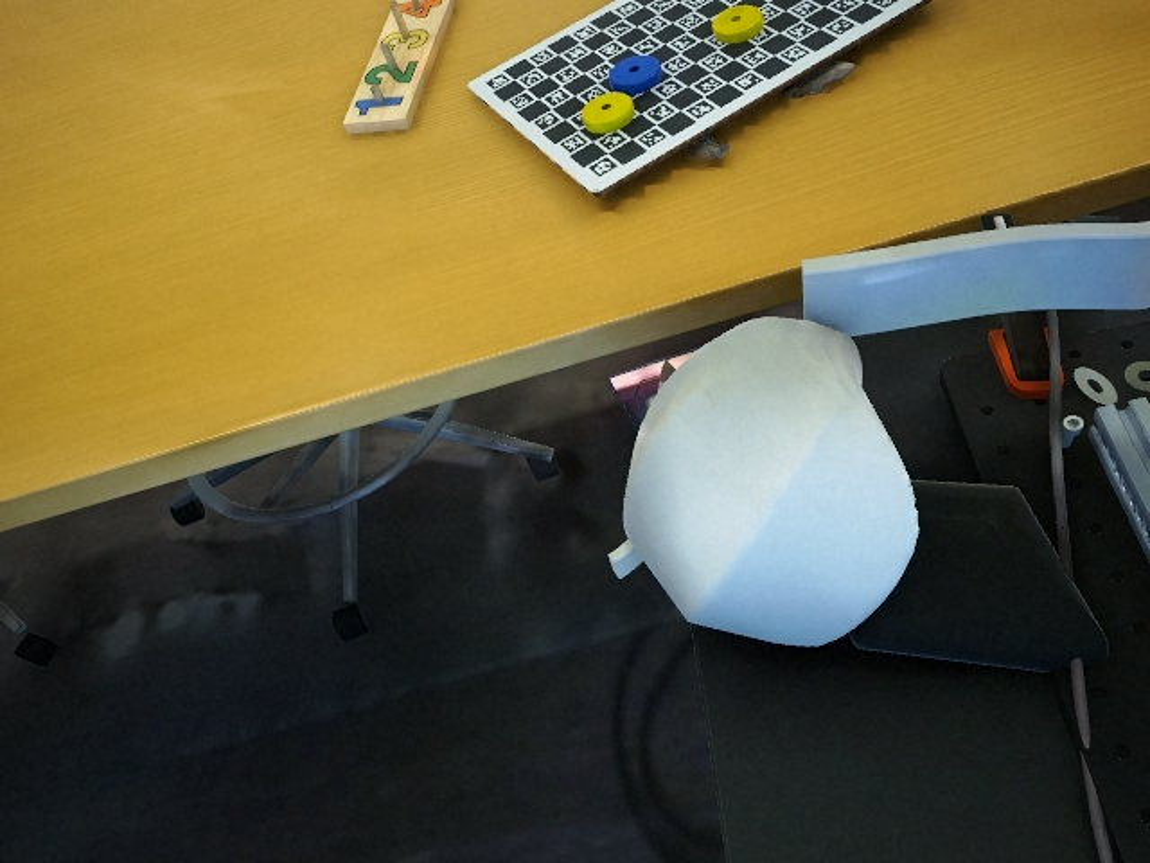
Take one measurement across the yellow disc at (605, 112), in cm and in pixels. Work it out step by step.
Real size ≈ 3.7 cm
Edges: (582, 112), (634, 112)
Apparent size = 634 - 582 = 52 px
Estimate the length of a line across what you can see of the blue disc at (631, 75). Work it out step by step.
Real size ≈ 3.7 cm
Edges: (611, 83), (660, 66)
Apparent size = √((660 - 611)² + (83 - 66)²) = 52 px
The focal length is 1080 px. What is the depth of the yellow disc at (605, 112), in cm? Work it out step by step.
Depth = focal length × real size / apparent size = 1080 × 3.7 / 52 = 76.8 cm
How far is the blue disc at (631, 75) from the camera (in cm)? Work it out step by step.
Depth = focal length × real size / apparent size = 1080 × 3.7 / 52 = 76.8 cm
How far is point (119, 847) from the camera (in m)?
1.63
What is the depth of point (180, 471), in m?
0.70
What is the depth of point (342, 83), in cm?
89.8
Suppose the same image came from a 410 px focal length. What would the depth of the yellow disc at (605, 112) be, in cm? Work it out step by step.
Depth = focal length × real size / apparent size = 410 × 3.7 / 52 = 29.2 cm
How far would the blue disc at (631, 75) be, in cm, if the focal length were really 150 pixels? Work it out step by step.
Depth = focal length × real size / apparent size = 150 × 3.7 / 52 = 10.7 cm
